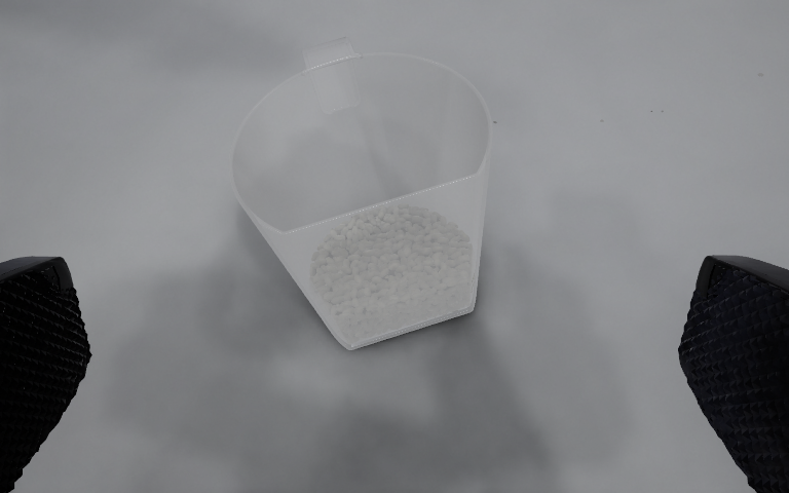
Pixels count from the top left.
> Estimate how far point (x=503, y=138) sits to the left or right of the gripper tips. Report lengths in millimetres. Just the number. Use signs: + is left.
-51
> What's the forward offset of the translucent plastic measuring cup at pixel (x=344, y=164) from the fingertips along the tool axis in millimetres? Just the number.
110
> Left or right of the gripper: the translucent plastic measuring cup?
left
